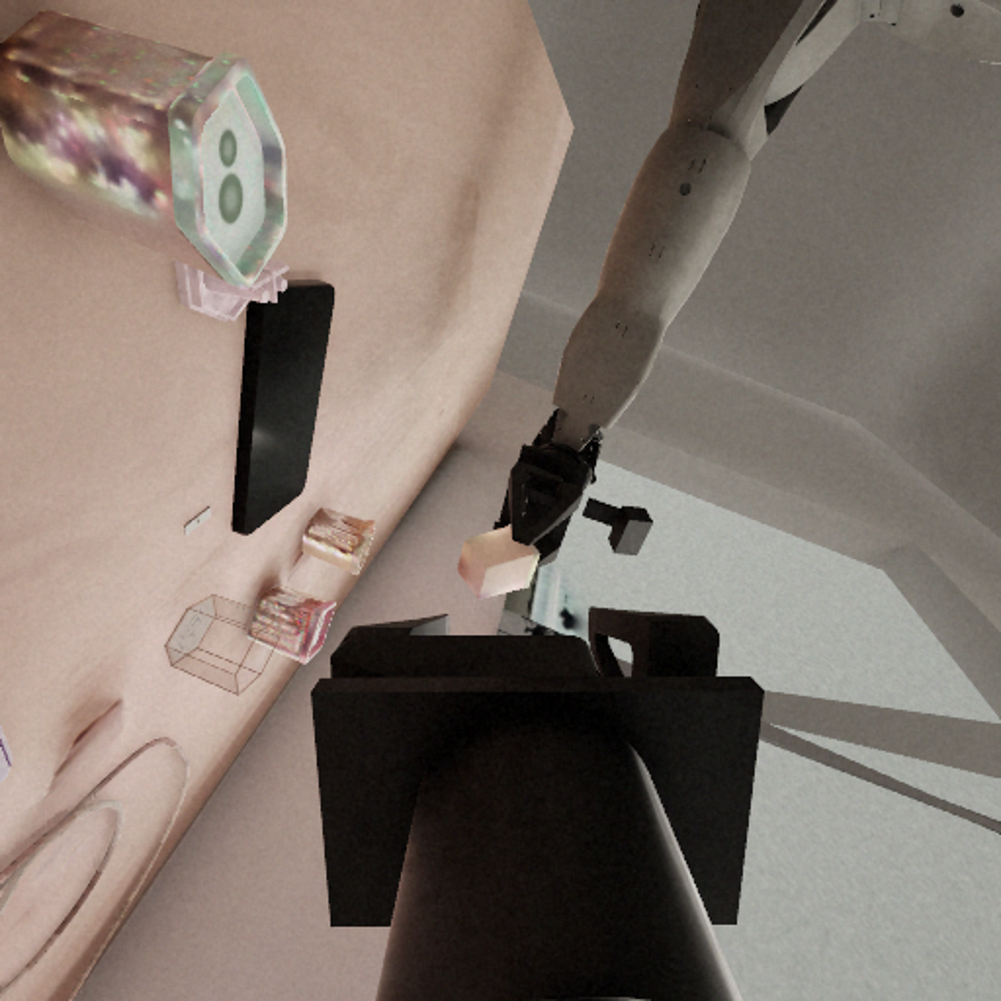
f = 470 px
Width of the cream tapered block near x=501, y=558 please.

That'd be about 0.066m.

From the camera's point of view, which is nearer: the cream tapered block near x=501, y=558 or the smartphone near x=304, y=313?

It looks like the smartphone is nearer.

